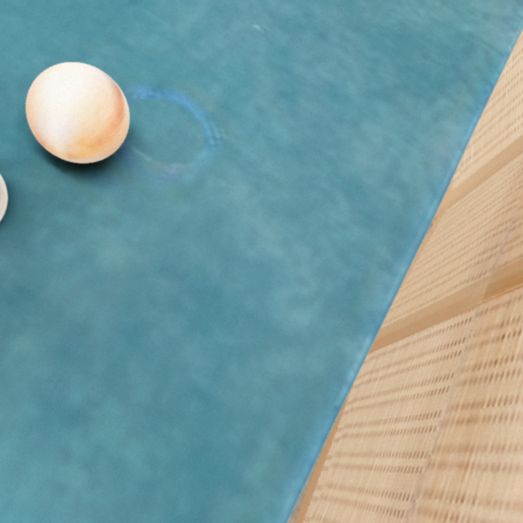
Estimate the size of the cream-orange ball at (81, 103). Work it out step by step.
Real size ~ 6.2 cm
Edges: (56, 155), (99, 69)
Size in the image = sqrt((99 - 56)**2 + (155 - 69)**2) = 96 px
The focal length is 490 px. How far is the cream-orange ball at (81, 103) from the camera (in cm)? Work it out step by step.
Distance = focal length * real size / size in the image = 490 * 6.2 / 96 = 31.6 cm
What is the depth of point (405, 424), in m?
0.75
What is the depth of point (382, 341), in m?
1.00
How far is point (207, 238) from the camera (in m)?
0.35
